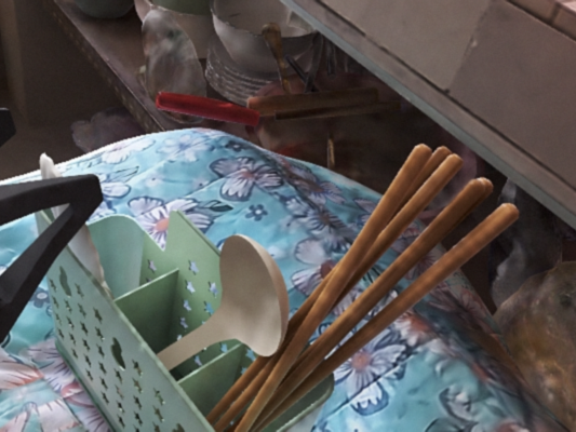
Seen from the camera, which is farther off, the clear bag at (186, 76) or pixel (315, 356)? Reply in plain English.
Answer: The clear bag at (186, 76), I'd say.
please estimate depth for the beige soup spoon at (245, 321)
In centimetres, please. A rough figure will do. Reply in plain English.
Answer: Looks like 31cm.
What distance separates pixel (155, 216) from the camera in centimetres? A rough figure will do. Reply in plain English.
Answer: I'd estimate 52cm.
